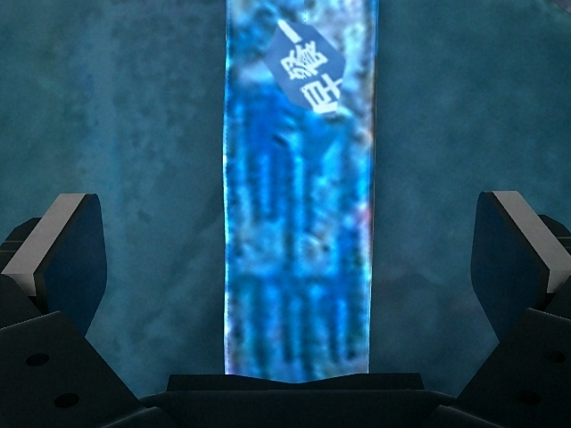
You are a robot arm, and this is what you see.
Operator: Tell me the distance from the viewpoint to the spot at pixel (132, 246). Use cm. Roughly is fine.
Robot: Estimated at 29 cm.
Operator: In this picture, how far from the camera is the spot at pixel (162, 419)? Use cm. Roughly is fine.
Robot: It's about 7 cm away.
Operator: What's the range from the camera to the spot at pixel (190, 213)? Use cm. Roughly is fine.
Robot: Looks like 29 cm.
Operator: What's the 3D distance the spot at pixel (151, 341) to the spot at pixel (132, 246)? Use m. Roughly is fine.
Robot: Around 0.04 m, point to point.
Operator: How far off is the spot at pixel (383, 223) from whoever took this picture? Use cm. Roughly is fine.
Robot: I'd say 29 cm.
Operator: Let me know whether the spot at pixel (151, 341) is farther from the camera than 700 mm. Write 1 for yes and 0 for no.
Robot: 0
